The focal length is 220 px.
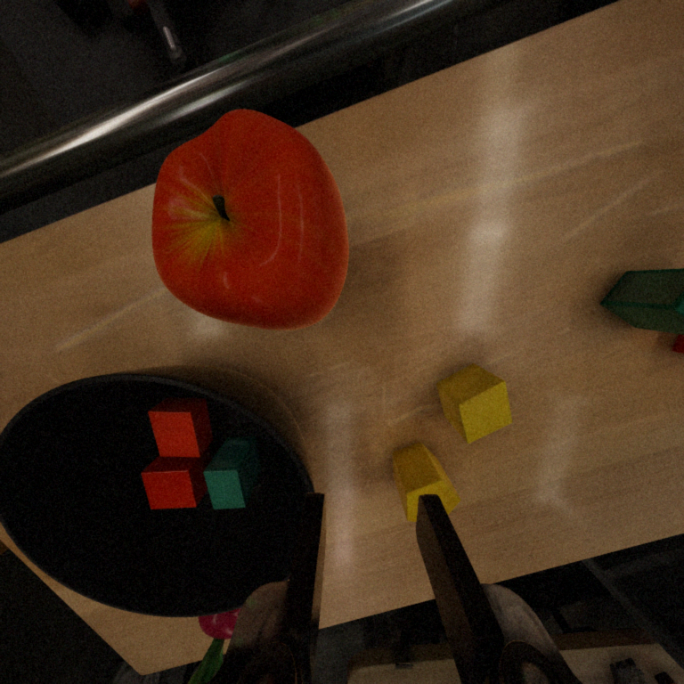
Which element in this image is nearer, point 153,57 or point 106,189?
point 153,57

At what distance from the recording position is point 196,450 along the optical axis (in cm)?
15.7

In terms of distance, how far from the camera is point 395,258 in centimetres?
15.1

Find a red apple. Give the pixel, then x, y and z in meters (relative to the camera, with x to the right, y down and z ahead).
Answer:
(240, 179), at (-0.031, -0.050, 0.067)

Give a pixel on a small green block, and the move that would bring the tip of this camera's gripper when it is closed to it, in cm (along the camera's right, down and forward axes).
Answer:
[235, 490], offset (-8.4, 3.3, 5.9)

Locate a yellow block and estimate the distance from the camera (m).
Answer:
[476, 394], 0.142 m

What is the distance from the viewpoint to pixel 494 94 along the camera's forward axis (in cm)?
12.9

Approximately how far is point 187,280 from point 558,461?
12.19 inches

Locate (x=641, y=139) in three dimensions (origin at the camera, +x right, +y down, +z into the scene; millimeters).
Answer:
(189, -128, 137)

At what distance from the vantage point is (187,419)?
0.150 metres

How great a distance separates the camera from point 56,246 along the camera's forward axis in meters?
0.142

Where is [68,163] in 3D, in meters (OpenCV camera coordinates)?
(-0.191, -0.125, 0.152)

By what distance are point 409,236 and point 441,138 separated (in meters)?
0.057

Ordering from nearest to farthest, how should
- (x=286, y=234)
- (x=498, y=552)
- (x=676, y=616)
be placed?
(x=286, y=234) < (x=498, y=552) < (x=676, y=616)

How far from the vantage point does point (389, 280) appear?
0.154 meters

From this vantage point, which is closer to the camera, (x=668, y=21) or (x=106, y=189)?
(x=668, y=21)

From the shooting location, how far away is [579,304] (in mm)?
163

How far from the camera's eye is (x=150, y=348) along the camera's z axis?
0.529ft

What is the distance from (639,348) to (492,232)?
6.23 inches

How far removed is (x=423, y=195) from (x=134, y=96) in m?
0.200

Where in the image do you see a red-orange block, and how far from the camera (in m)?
[176, 417], 0.149 m
